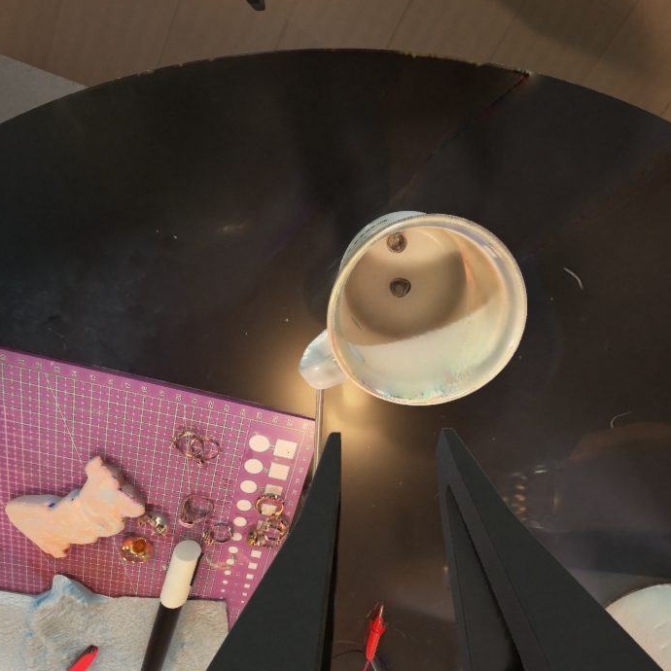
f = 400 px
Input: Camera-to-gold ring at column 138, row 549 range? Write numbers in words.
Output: Two hundred eighty-one millimetres
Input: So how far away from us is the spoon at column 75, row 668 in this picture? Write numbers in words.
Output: Three hundred twenty-six millimetres
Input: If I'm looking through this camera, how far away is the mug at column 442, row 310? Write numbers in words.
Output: Two hundred twenty-four millimetres
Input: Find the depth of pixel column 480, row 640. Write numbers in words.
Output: Ninety-three millimetres
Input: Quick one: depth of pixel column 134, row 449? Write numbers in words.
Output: Two hundred sixty-two millimetres
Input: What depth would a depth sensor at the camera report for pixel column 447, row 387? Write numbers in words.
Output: One hundred seventy-two millimetres
